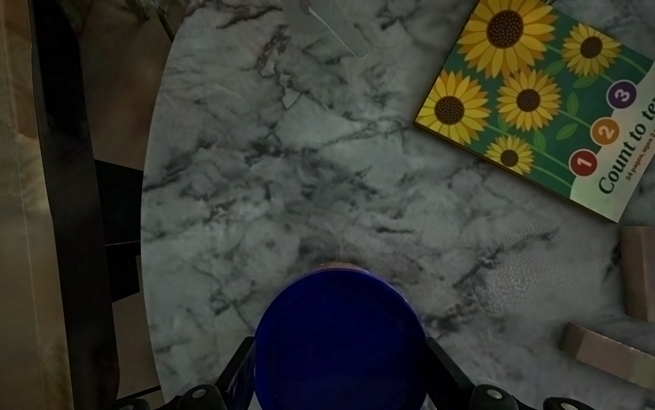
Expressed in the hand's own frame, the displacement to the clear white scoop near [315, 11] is 2 cm left, 23 cm up and 5 cm forward.
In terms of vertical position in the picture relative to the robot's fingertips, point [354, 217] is further up.
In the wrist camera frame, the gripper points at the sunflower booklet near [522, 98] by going up.
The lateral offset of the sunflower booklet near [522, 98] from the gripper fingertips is 16 cm right.
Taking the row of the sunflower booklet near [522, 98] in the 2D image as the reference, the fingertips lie below it.
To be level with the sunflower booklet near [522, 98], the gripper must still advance 7 cm.
